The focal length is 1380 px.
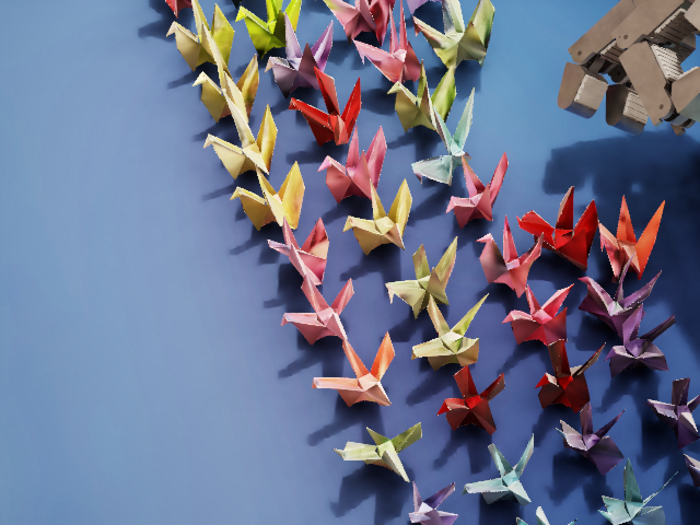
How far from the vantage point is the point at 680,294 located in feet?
2.85

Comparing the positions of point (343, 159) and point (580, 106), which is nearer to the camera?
point (580, 106)

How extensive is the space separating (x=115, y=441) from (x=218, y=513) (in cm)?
7.7

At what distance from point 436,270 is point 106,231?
0.22m

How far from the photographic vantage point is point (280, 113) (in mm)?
929

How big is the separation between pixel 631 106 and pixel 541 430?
20.5cm

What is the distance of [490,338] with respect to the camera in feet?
2.80

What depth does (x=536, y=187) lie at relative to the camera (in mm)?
903

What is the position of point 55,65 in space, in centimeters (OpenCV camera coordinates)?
(-20.2, -13.5, 94.6)

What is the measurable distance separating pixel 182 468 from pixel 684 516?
0.967ft

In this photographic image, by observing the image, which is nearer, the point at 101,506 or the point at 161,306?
the point at 101,506

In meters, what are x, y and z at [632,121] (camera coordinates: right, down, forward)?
(0.174, -0.087, 0.850)

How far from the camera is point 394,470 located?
0.78 m

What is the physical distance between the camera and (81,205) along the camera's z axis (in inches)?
35.22

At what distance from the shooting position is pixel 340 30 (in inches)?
37.83

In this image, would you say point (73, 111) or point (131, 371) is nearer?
point (131, 371)

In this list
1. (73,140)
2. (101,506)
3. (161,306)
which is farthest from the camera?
(73,140)

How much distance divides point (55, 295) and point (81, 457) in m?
0.11

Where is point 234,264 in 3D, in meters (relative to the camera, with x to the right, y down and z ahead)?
(-0.073, 0.001, 0.875)

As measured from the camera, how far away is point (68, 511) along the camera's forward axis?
0.80 m

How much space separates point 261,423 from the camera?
826 millimetres

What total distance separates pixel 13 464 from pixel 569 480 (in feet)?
1.07

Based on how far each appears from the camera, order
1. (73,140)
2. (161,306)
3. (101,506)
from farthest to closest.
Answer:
(73,140) → (161,306) → (101,506)
